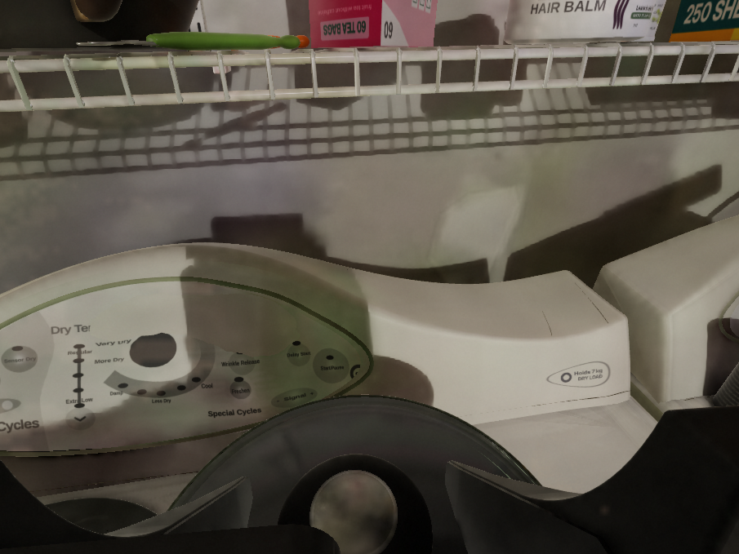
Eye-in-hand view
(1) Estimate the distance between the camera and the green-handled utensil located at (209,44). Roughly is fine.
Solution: Approximately 22 centimetres.
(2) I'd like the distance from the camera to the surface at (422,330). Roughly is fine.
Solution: Approximately 34 centimetres.
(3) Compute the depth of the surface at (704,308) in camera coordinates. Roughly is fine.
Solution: Approximately 38 centimetres.
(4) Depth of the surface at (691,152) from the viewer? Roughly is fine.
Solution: Approximately 69 centimetres.
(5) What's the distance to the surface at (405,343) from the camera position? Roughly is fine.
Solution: Approximately 34 centimetres.
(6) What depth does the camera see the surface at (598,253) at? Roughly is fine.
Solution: Approximately 77 centimetres.
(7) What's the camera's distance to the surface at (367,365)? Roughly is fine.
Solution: Approximately 34 centimetres.
